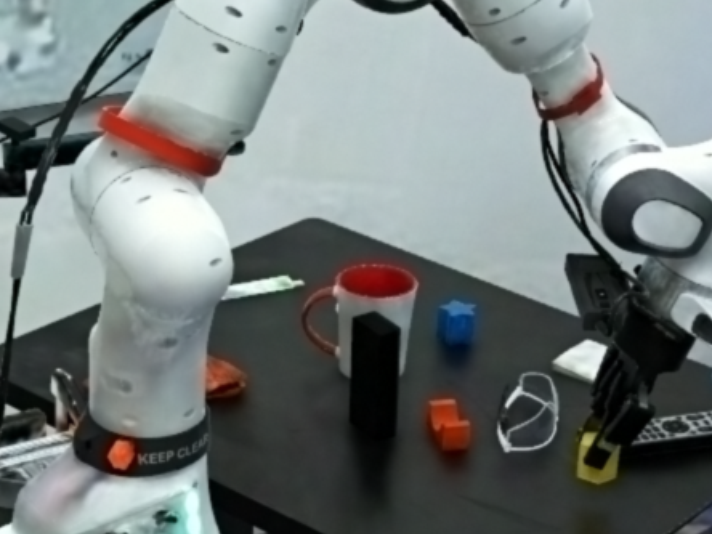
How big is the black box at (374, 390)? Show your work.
Physical size ≈ 13.8 cm
Opposite edges: (373, 439), (376, 311)
Size in pixels = √((376 - 373)² + (439 - 311)²) = 128 px
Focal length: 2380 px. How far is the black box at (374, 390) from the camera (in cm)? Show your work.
Depth = focal length × physical size / size in pixels = 2380 × 13.8 / 128 = 256.6 cm
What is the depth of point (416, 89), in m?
3.521
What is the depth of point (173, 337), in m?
2.141
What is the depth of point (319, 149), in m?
3.494
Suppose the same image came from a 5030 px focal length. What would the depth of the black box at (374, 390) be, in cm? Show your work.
Depth = focal length × physical size / size in pixels = 5030 × 13.8 / 128 = 542.3 cm
